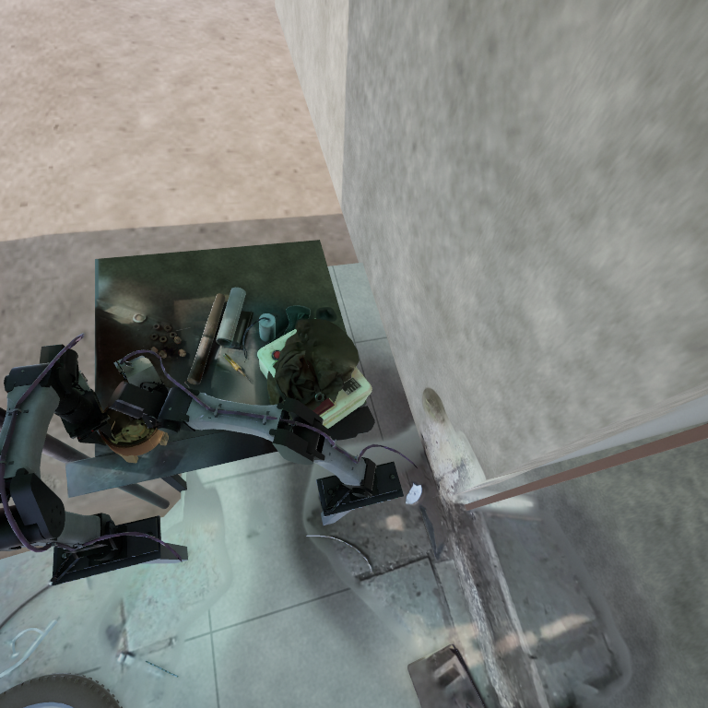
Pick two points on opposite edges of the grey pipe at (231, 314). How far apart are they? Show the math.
Physical size ~ 19.5 cm
Opposite edges: (222, 345), (240, 287)
Size in pixels = sqrt((240 - 222)**2 + (345 - 287)**2) = 61 px
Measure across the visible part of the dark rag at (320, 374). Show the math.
Physical size ~ 19.6 cm
Opposite edges: (280, 352), (343, 387)
Size in pixels = sqrt((343 - 280)**2 + (387 - 352)**2) = 72 px
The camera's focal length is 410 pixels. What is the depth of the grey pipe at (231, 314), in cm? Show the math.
Depth = focal length * physical size / size in pixels = 410 * 19.5 / 61 = 131.1 cm
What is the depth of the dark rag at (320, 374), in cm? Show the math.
Depth = focal length * physical size / size in pixels = 410 * 19.6 / 72 = 111.6 cm
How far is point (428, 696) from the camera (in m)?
1.603
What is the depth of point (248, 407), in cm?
77.3
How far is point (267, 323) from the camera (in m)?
1.206
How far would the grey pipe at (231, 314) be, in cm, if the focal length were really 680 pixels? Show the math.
Depth = focal length * physical size / size in pixels = 680 * 19.5 / 61 = 217.4 cm
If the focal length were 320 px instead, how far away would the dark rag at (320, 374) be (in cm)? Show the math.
Depth = focal length * physical size / size in pixels = 320 * 19.6 / 72 = 87.1 cm
